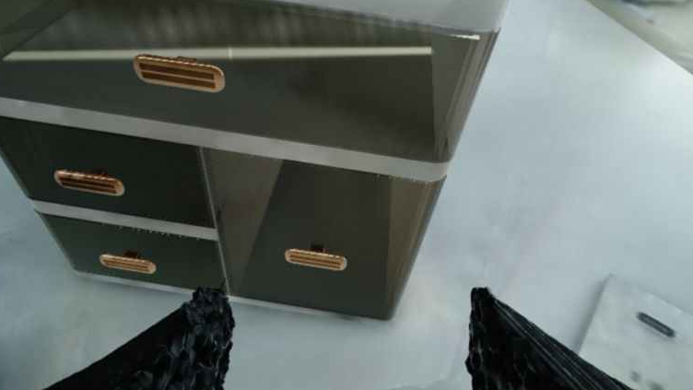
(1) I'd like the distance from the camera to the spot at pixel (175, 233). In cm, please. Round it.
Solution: Approx. 24 cm.
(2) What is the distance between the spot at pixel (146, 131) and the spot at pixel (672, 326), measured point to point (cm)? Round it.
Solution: Approx. 35 cm.
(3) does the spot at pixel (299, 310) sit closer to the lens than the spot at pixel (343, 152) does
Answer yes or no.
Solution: No.
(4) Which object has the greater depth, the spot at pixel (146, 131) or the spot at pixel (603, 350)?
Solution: The spot at pixel (603, 350).
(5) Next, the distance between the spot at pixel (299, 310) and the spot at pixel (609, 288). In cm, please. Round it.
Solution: Approx. 22 cm.
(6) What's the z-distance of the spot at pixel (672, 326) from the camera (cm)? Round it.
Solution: Approx. 29 cm.
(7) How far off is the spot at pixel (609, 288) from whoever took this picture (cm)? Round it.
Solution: Approx. 31 cm.
